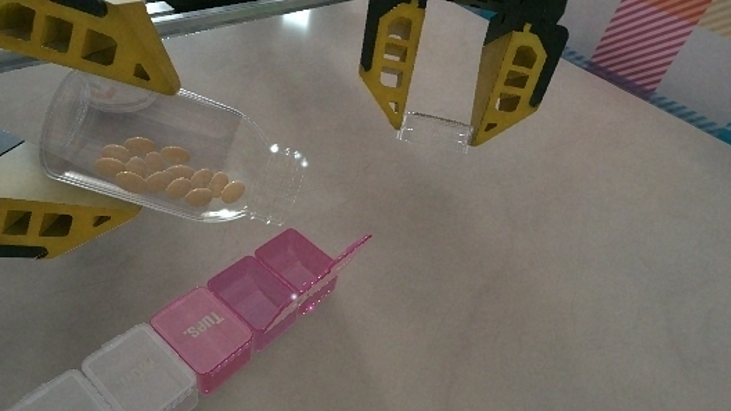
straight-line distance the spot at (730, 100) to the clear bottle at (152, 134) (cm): 60.4
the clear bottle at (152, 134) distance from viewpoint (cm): 17.9
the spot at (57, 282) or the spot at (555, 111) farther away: spot at (555, 111)
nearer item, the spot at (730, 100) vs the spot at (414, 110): spot at (414, 110)
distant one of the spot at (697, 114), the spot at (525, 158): spot at (697, 114)
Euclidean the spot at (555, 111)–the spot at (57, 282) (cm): 42.3
